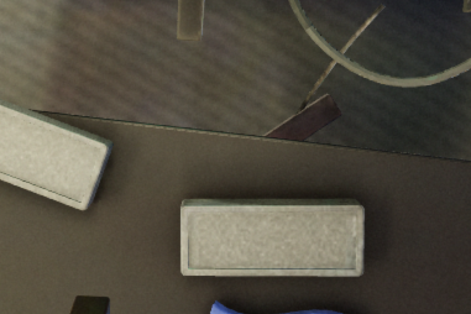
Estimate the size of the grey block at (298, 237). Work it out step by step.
Real size ≈ 12.5 cm
Opposite edges: (180, 237), (363, 237)
Size in pixels = 363 − 180 = 183 px
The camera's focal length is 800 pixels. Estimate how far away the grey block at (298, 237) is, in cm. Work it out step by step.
Distance from the camera = focal length × real size ÷ size in pixels = 800 × 12.5 ÷ 183 = 54.6 cm
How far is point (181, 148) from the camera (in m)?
0.578
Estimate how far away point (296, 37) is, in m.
1.283
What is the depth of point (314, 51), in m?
1.284
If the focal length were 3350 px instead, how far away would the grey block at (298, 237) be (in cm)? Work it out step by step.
Distance from the camera = focal length × real size ÷ size in pixels = 3350 × 12.5 ÷ 183 = 228.8 cm
